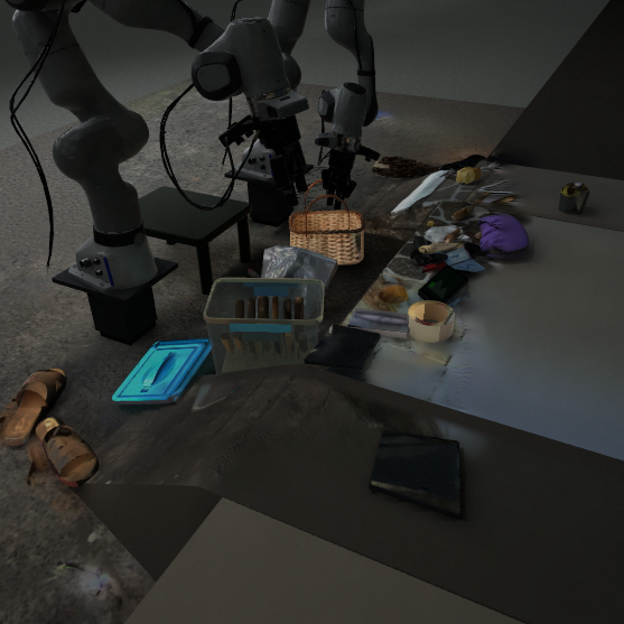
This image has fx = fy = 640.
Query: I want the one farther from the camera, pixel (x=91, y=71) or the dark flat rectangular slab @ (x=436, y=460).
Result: Pixel (x=91, y=71)
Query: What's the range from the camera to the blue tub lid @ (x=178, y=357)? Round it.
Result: 1.5 m
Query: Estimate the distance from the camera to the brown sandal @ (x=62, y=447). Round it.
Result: 1.3 m
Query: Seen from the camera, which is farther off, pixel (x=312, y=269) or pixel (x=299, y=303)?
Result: Pixel (x=312, y=269)
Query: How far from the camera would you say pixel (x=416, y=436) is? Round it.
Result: 1.1 m
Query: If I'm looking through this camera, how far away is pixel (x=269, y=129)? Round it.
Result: 1.2 m
